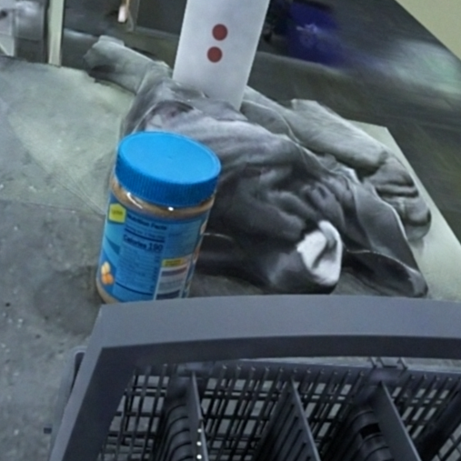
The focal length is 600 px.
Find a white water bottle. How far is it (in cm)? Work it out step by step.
Position in the image: (223, 39)
Edges: (186, 9), (261, 28)
Span in the image = sqrt((261 - 186)**2 + (28 - 9)**2) = 77 px
Actual span ~ 8.8 cm
Distance from the camera = focal length * actual span / span in the image = 600 * 8.8 / 77 = 68.6 cm
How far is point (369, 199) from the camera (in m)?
0.630
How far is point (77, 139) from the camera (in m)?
0.680
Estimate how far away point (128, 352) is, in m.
0.155
